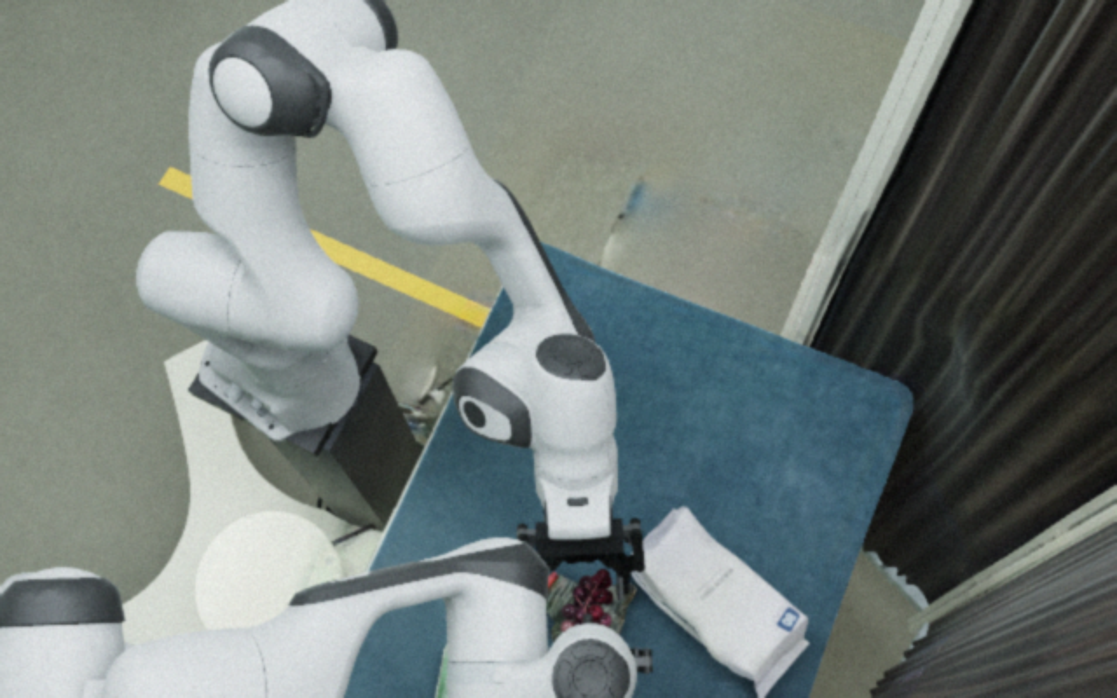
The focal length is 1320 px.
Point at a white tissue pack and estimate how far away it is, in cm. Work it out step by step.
Position in the image: (700, 588)
Edge pixels: (647, 534), (790, 664)
Span in the image = √((790 − 647)² + (664 − 534)²) = 193 px
Actual span ≈ 23.9 cm
Distance = focal length × actual span ÷ span in the image = 1320 × 23.9 ÷ 193 = 163.5 cm
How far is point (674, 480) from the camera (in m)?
1.783
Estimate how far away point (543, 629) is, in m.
1.251
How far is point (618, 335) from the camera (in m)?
1.855
